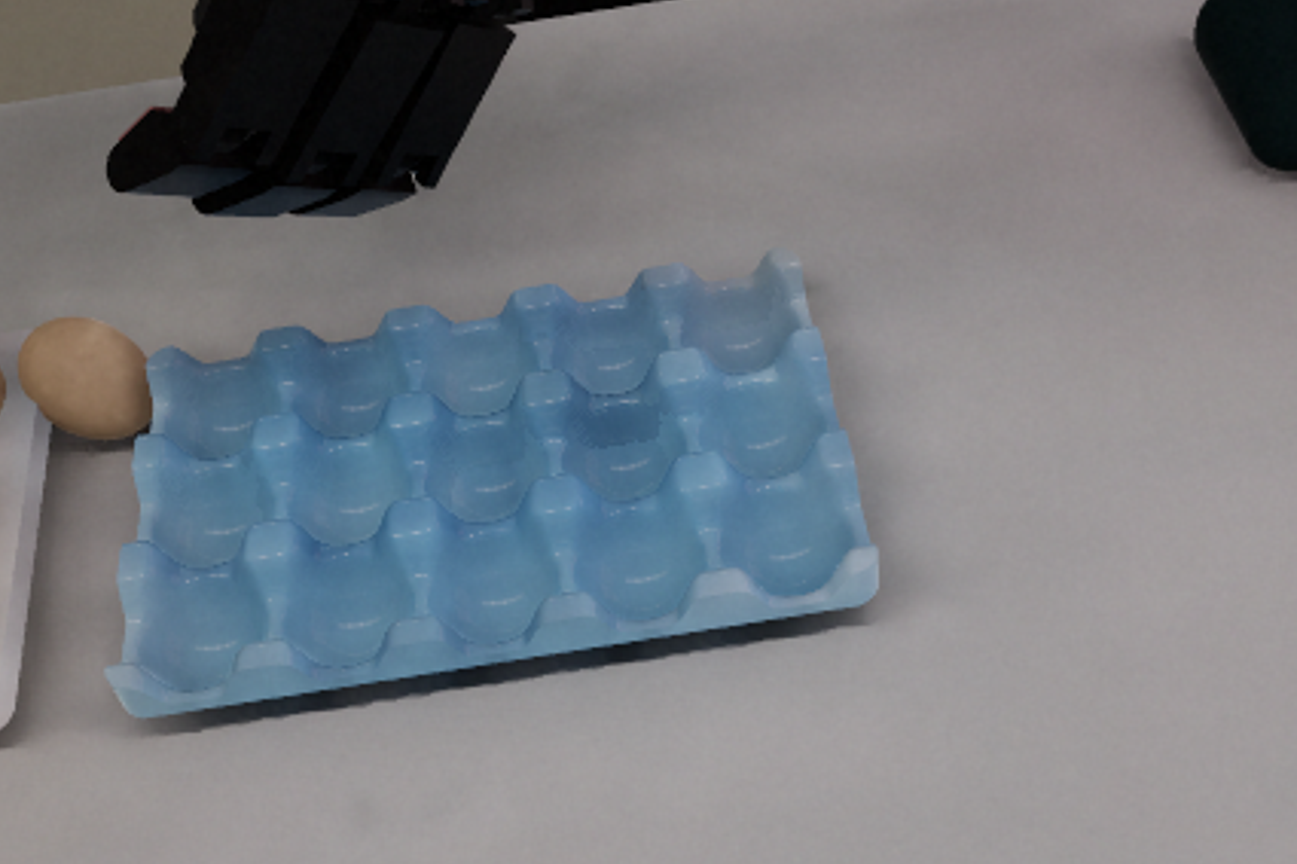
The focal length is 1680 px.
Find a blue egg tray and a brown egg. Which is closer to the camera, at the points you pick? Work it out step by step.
Blue egg tray: pixel (526, 511), depth ~ 53.8 cm
Brown egg: pixel (62, 364), depth ~ 60.0 cm
Compare the depths: 53.8 < 60.0
Closer to the camera: blue egg tray
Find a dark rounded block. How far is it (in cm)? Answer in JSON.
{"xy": [1277, 105], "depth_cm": 63.0}
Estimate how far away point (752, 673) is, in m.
0.52
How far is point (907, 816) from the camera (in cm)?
48.3
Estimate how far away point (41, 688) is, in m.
0.55
